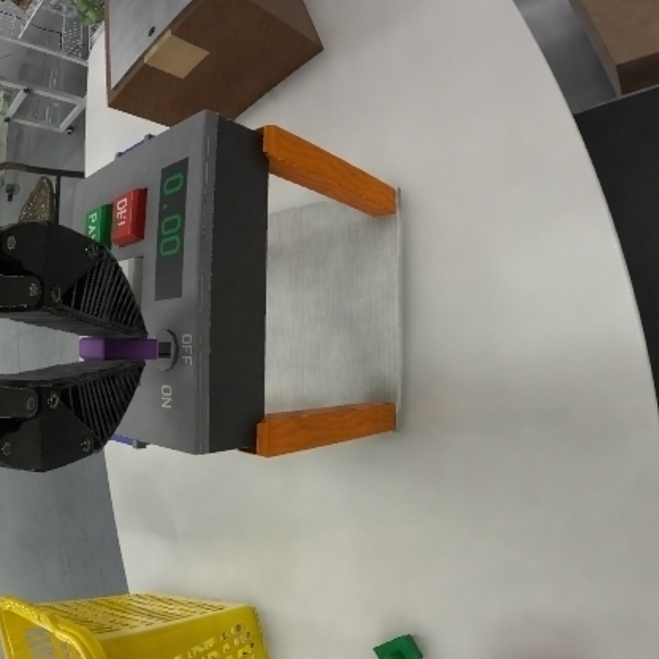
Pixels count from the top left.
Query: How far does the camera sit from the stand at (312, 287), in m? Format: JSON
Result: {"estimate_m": 0.379}
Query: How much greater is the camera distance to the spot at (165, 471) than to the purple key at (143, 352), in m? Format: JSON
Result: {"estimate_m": 0.304}
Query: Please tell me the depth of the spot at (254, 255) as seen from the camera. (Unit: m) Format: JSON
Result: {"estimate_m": 0.234}
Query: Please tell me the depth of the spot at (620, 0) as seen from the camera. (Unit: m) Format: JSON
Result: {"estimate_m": 0.629}
